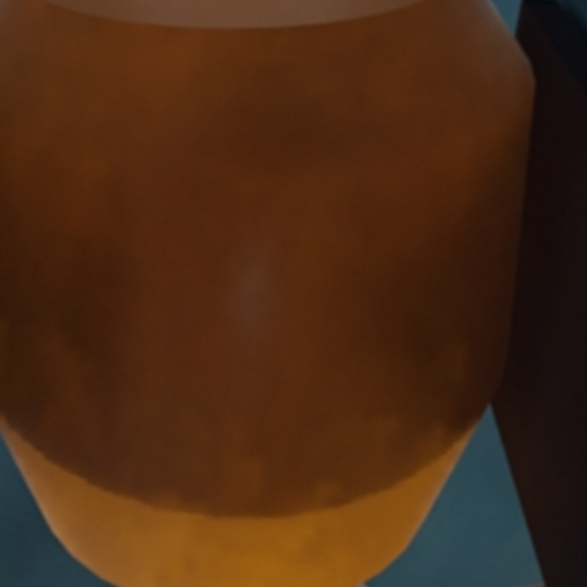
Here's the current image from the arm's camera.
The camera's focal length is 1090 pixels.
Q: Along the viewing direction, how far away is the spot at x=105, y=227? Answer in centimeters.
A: 5.1
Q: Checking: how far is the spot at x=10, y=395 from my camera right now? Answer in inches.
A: 2.4
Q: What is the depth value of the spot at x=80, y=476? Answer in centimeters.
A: 6.0
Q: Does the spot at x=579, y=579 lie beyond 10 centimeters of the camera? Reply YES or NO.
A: NO.
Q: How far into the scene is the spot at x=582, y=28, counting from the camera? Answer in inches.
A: 2.6
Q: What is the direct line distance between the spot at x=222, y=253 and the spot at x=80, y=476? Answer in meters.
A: 0.017
